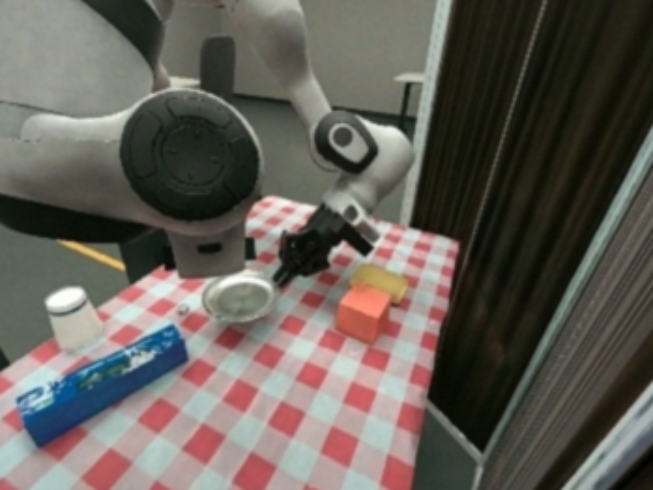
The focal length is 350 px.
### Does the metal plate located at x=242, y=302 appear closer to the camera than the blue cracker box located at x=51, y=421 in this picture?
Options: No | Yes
No

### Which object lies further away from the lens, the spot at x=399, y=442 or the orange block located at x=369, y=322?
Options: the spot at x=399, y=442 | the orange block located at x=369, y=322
the orange block located at x=369, y=322

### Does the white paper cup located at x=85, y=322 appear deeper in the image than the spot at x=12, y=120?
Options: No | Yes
Yes

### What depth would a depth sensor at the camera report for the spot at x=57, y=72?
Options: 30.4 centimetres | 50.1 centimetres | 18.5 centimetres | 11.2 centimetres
18.5 centimetres

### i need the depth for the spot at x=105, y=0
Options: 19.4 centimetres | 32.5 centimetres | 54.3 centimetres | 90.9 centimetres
19.4 centimetres

